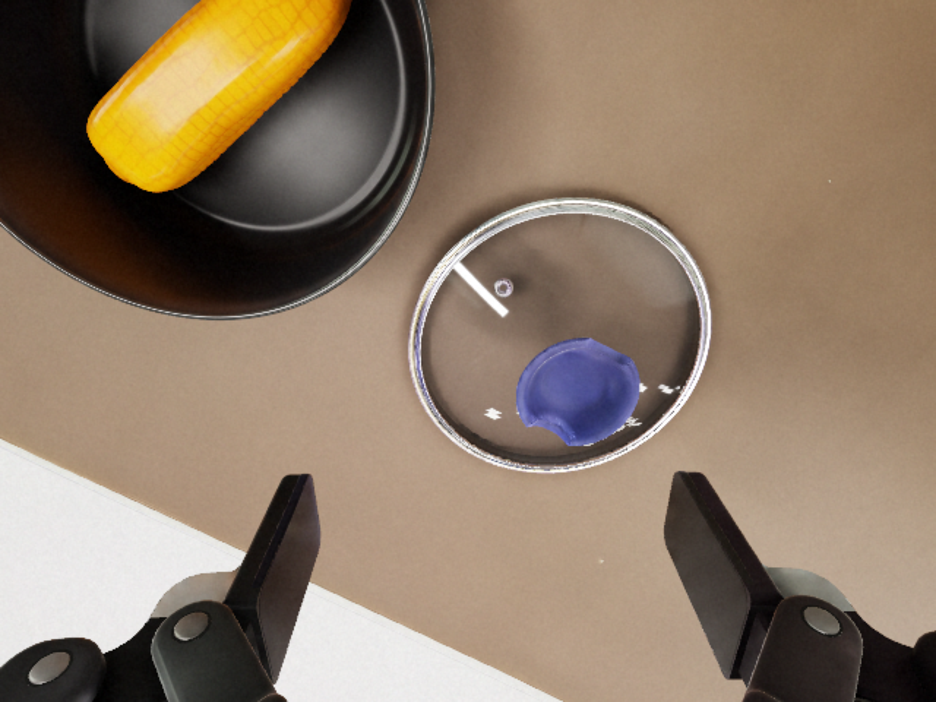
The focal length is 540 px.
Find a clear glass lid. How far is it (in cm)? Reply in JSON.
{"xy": [516, 337], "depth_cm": 28.4}
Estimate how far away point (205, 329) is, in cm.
30.1
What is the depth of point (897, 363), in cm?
33.1
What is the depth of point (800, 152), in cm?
27.3
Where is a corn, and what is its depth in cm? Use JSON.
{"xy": [161, 108], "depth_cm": 21.6}
